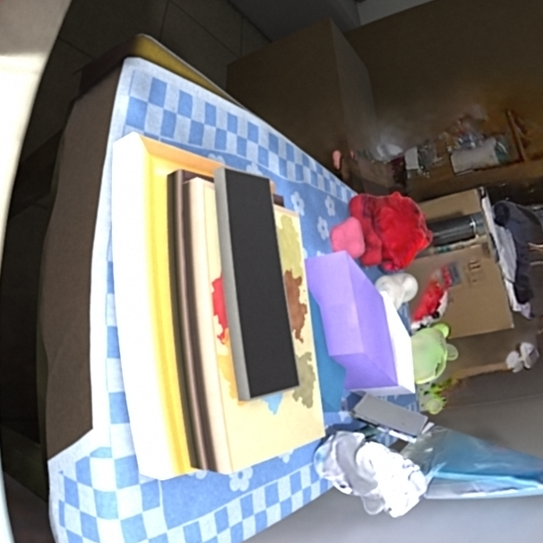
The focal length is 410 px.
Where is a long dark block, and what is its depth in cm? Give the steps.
Pixel: (236, 190)
Endpoints: (236, 168), (269, 395)
Size in the image = sqrt((269 - 236)^2 + (395 - 168)^2) = 229 px
Actual size: about 16.0 cm
Distance = focal length * actual size / size in the image = 410 * 16.0 / 229 = 28.6 cm
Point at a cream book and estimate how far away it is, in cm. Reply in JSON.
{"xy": [238, 422], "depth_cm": 23.4}
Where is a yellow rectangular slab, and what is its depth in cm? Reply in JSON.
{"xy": [150, 367], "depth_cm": 21.9}
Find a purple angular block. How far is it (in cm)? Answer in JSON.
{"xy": [335, 275], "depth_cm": 40.3}
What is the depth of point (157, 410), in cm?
21.3
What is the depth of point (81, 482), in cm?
19.3
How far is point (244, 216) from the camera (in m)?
0.281
